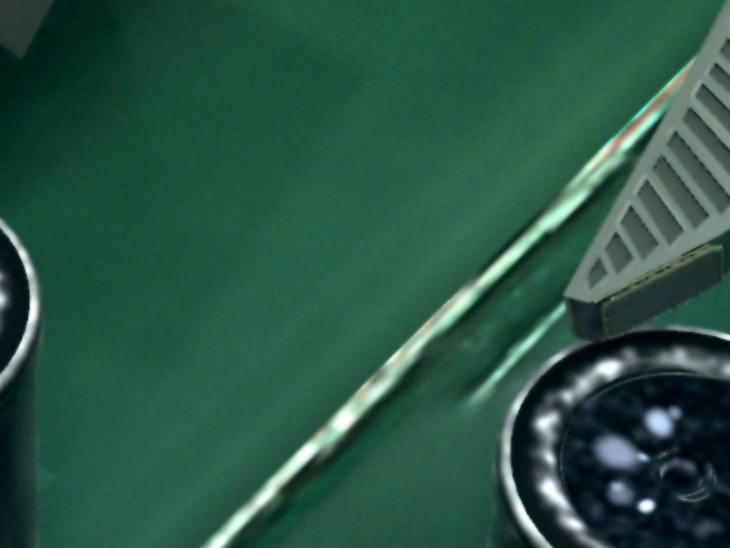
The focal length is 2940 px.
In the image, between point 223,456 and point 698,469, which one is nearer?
point 698,469

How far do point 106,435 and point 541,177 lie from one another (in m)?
0.124

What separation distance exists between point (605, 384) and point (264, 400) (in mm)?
134

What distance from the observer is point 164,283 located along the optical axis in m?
0.643

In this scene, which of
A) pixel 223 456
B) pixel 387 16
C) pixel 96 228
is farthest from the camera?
pixel 387 16

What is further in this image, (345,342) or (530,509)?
(345,342)

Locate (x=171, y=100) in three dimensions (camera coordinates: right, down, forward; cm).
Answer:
(-4.5, -4.0, 68.0)

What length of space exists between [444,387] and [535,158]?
73 millimetres

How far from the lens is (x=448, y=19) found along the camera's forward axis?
2.311ft

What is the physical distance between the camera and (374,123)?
0.680 m

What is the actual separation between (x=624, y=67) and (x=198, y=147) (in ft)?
0.346

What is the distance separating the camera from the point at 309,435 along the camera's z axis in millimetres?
618

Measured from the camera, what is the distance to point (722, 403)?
50.6 centimetres

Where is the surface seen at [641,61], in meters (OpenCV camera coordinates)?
(0.066, -0.051, 0.700)

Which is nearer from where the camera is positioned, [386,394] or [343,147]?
[386,394]

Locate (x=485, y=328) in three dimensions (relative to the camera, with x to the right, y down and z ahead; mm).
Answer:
(26, 12, 641)

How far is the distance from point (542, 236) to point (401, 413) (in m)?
0.062

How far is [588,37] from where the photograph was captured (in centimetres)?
70.4

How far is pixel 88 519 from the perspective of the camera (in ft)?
1.967

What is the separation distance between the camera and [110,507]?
60.2 centimetres

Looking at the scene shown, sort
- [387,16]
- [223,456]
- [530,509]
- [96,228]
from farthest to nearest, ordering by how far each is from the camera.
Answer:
[387,16] → [96,228] → [223,456] → [530,509]

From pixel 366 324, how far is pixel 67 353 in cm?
6.5

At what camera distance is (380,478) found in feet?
2.008
